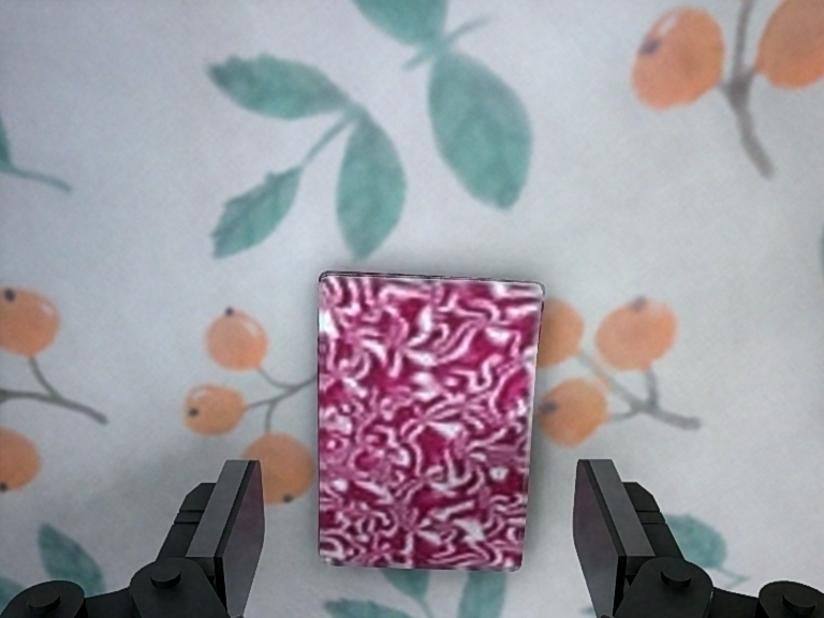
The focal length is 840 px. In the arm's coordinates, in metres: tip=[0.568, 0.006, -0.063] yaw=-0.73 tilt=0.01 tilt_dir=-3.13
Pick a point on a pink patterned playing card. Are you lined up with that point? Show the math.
Pink patterned playing card: pixel (417, 469)
Going straight down, the gripper lands at: (418, 416)
Gap right in the image ≈ -0.001 m
Gap up in the image ≈ -0.016 m
Image right, in the arm's axes = (cos(yaw), sin(yaw)) = (cos(-0.73), sin(-0.73)) = (0.745, -0.667)
Image up, in the arm's axes = (-sin(yaw), cos(yaw)) = (0.667, 0.745)
Move = gap right × image right + gap up × image up = -0.001 × (0.745, -0.667) + (-0.016) × (0.667, 0.745) = (-0.011, -0.011) m
Goal = tip + move = (0.568, 0.006) + (-0.011, -0.011) = (0.557, -0.005) m
Distance to move = √((-0.011)² + (-0.011)²) = 0.016 m
Lined up (within 0.02 m)? 0.016 < 0.02, so yes
